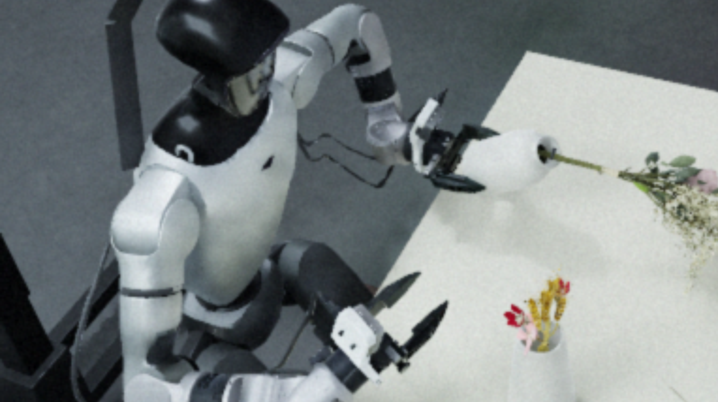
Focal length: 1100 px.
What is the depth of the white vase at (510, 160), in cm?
147.9
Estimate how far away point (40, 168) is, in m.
2.838
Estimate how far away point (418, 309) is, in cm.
147.3
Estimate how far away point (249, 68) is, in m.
1.172
